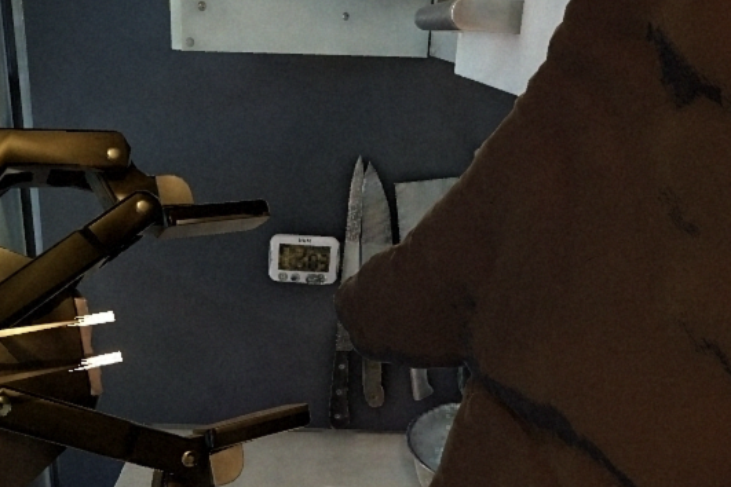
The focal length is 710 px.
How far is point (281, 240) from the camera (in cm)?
86.0
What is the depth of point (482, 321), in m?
0.23
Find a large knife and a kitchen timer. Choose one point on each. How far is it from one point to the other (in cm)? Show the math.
Large knife: at (383, 240), depth ≈ 88.5 cm
Kitchen timer: at (299, 259), depth ≈ 87.0 cm
Difference in the image plane ≈ 10.5 cm
Depth difference = 88.5 - 87.0 = 1.5 cm
Straight-line distance = √(difference in the image plane² + depth difference²) = √(10.5² + 1.5²) = 10.6 cm
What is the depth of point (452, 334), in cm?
25.4
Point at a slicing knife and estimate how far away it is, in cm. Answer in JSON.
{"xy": [340, 402], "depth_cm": 95.3}
